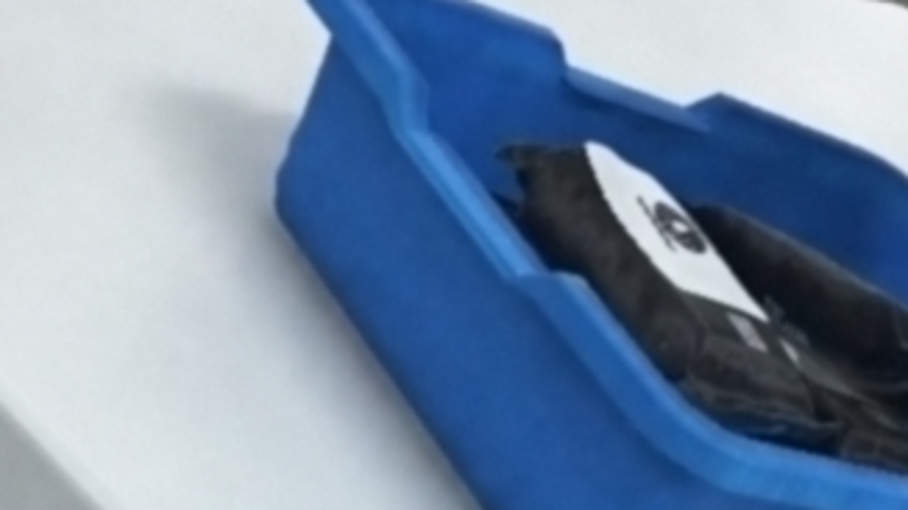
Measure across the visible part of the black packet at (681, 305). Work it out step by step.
Physical span ≈ 13.0 cm
Edge pixels: (518, 142), (810, 434)
Span in pixels = √((810 − 518)² + (434 − 142)²) = 413 px
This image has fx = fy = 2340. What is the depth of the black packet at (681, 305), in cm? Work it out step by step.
Distance from the camera = focal length × physical span / span in pixels = 2340 × 13.0 / 413 = 73.7 cm
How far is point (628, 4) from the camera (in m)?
1.212
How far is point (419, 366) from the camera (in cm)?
68.0
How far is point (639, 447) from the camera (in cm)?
61.7
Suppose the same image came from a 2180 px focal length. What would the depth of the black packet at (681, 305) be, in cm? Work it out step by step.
Distance from the camera = focal length × physical span / span in pixels = 2180 × 13.0 / 413 = 68.6 cm
